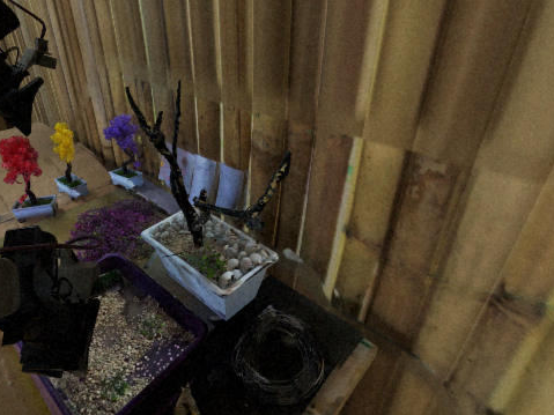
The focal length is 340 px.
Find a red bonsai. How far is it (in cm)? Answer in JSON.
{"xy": [22, 160], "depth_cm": 87.3}
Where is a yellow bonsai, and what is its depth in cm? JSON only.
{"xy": [64, 184], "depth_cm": 102.9}
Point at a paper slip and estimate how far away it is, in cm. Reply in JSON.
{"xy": [229, 200], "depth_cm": 86.4}
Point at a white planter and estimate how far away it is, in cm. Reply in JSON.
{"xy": [219, 301], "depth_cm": 60.0}
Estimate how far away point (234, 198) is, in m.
0.853
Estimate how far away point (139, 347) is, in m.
0.591
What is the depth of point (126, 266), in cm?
72.9
